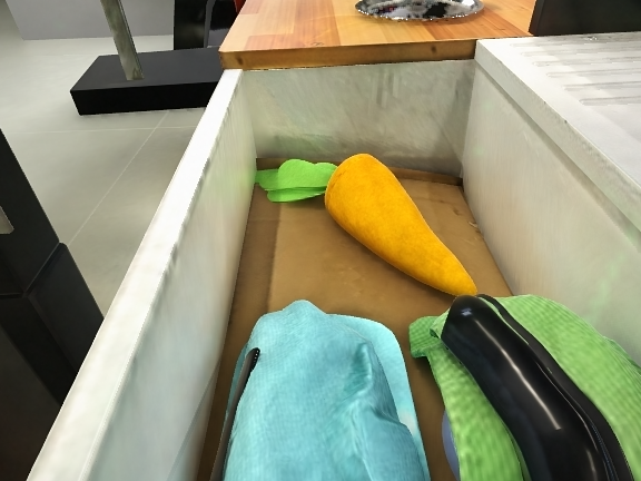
For this photo, is the surface at <477, 465> or the carrot plushie at pixel <393, 227> closer to the camera?
A. the carrot plushie at pixel <393, 227>
B. the surface at <477, 465>
=> B
The surface at <1, 109> and the surface at <612, 28>: which of them is farther from the lens?
A. the surface at <1, 109>
B. the surface at <612, 28>
=> A
Which of the surface at <620, 280> or the surface at <457, 105> is the shorter distance from the camera?
A. the surface at <620, 280>
B. the surface at <457, 105>
=> A
So how far away from us is the surface at <353, 12> in this picture?
A. 51.0 centimetres
B. 107.6 centimetres
C. 74.1 centimetres
D. 35.2 centimetres
=> D
What is the depth value of the surface at <267, 79>?
A. 19.7 centimetres
B. 29.0 centimetres
=> B
How far are the surface at <353, 12> and the carrot plushie at pixel <393, 227> from each other?
A. 96.0 centimetres
B. 21.1 centimetres
C. 45.0 centimetres
D. 205.0 centimetres
=> B
